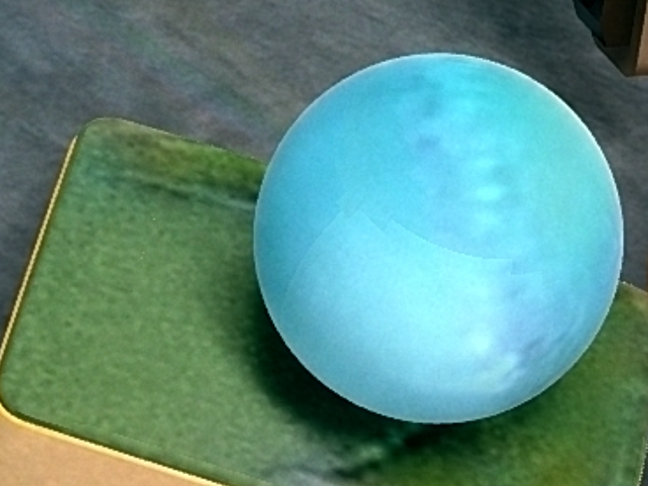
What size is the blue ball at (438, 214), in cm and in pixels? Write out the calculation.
Real span ~ 6.0 cm
Edge pixels: (438, 52), (438, 422)
Span in pixels = 422 - 52 = 370 px
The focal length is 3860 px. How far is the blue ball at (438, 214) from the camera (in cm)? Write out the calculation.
Depth = focal length * real span / span in pixels = 3860 * 6.0 / 370 = 62.6 cm
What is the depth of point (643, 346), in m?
0.677
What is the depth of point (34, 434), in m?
0.636
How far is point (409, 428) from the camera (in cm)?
65.1
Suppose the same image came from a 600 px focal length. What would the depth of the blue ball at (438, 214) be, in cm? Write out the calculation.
Depth = focal length * real span / span in pixels = 600 * 6.0 / 370 = 9.7 cm
